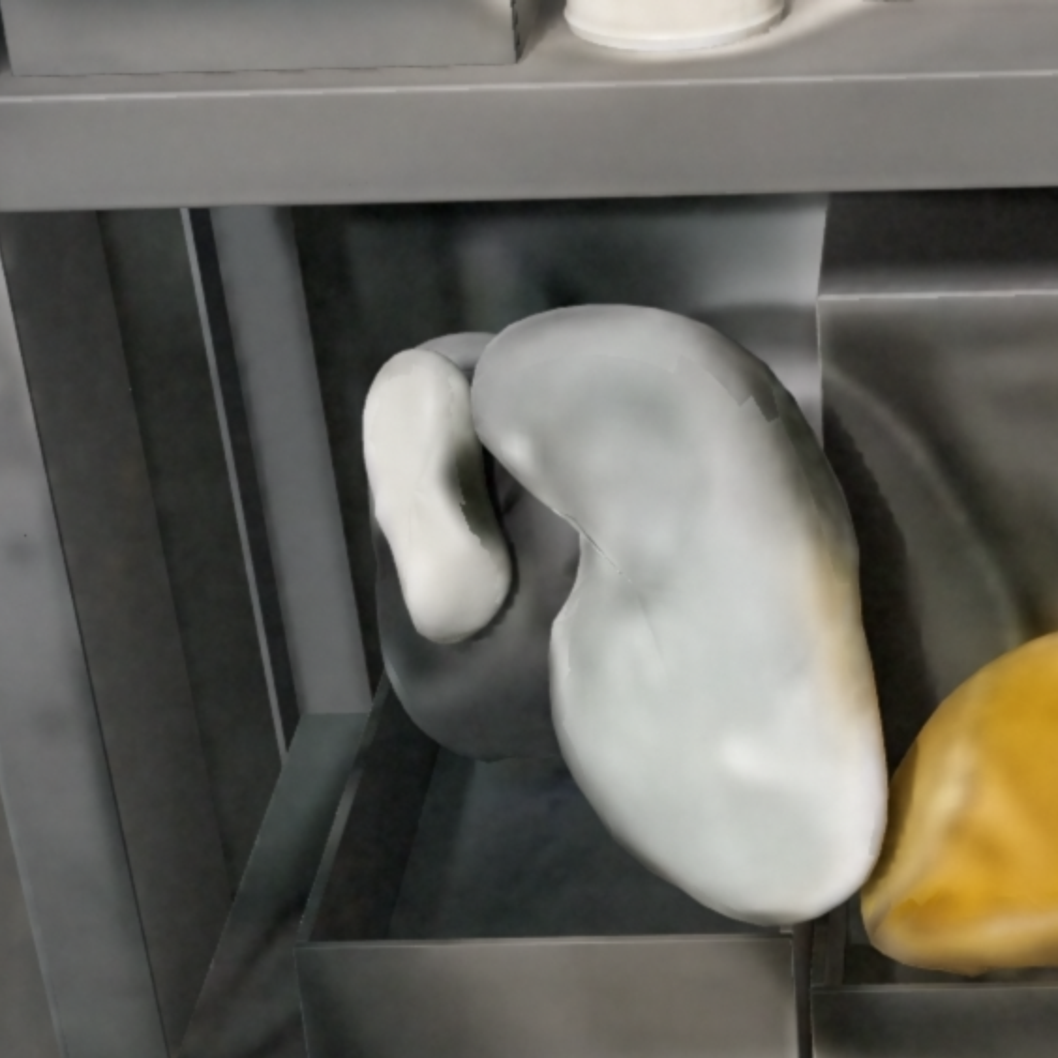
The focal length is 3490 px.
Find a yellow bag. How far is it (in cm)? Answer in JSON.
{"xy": [1036, 820], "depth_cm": 99.7}
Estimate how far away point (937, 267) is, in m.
1.03
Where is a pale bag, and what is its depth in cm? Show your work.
Pixel: (696, 591)
Edge pixels: (618, 304), (782, 924)
Size in pixels = √((782 − 618)² + (924 − 304)²) = 641 px
Physical size ≈ 18.0 cm
Distance from the camera = focal length × physical size ÷ size in pixels = 3490 × 18.0 ÷ 641 = 98.0 cm
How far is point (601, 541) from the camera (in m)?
0.97
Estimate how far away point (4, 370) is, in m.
0.88
